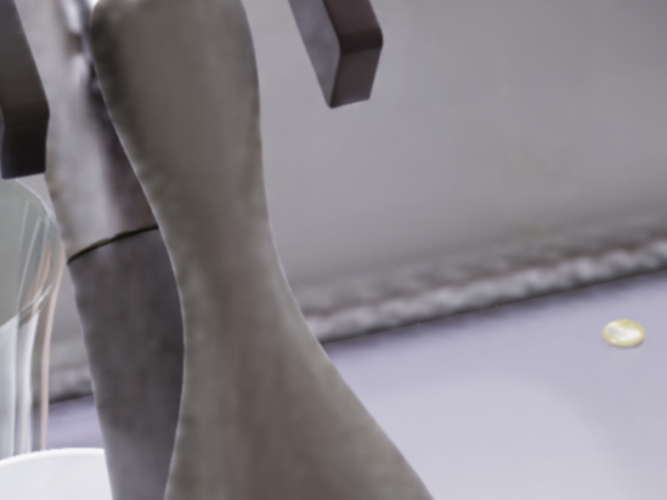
* **the spot at pixel (614, 455) distance from viewpoint:** 110.2 cm.
* **closest between the spot at pixel (535, 7) and the spot at pixel (186, 81):** The spot at pixel (186, 81).
* **range to the spot at pixel (214, 348):** 56.2 cm.
* **distance from camera to the spot at pixel (397, 232):** 114.0 cm.
* **depth reading for the spot at pixel (462, 51):** 110.9 cm.
* **the spot at pixel (633, 107) z-depth:** 114.3 cm.
